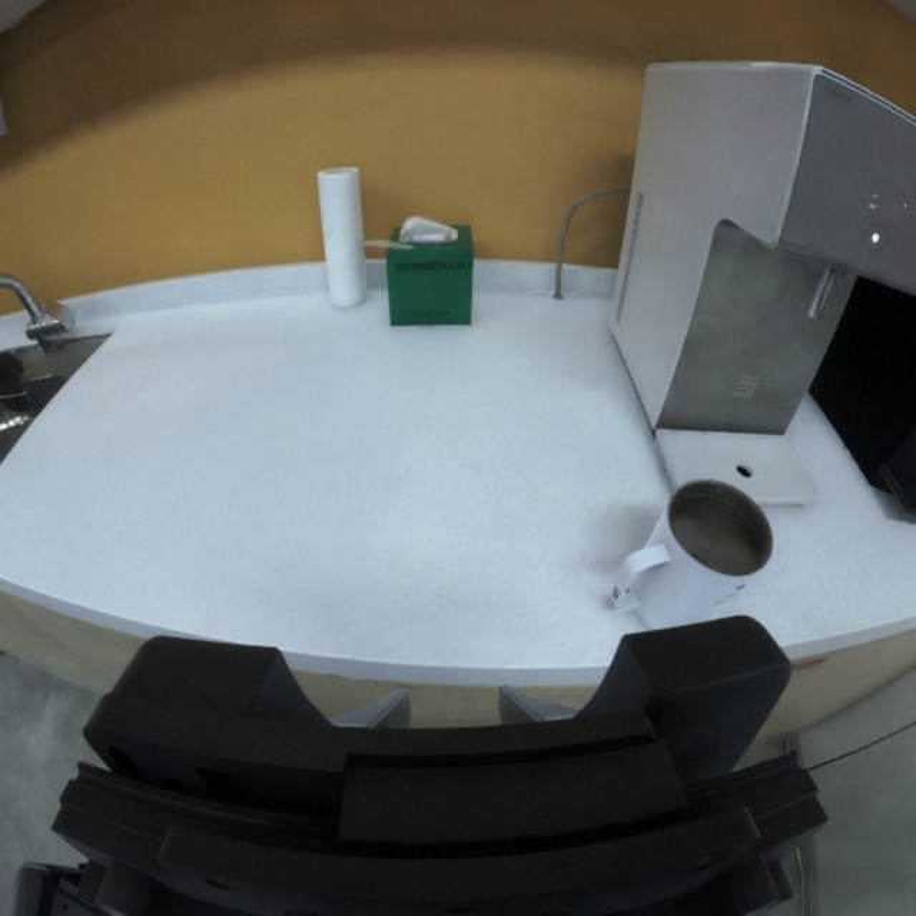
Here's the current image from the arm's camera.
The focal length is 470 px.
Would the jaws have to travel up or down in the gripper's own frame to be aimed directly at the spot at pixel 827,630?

down

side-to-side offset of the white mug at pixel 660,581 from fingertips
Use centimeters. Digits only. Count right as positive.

15

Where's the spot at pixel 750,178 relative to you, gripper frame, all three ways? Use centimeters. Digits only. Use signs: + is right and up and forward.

[22, 22, 19]

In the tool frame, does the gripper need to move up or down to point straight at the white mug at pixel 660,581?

down

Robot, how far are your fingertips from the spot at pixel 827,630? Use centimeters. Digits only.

38

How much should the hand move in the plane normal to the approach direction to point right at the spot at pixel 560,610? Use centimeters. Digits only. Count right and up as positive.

[9, -10]

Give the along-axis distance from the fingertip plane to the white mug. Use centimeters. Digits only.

13

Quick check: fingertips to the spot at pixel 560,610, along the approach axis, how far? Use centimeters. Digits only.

16

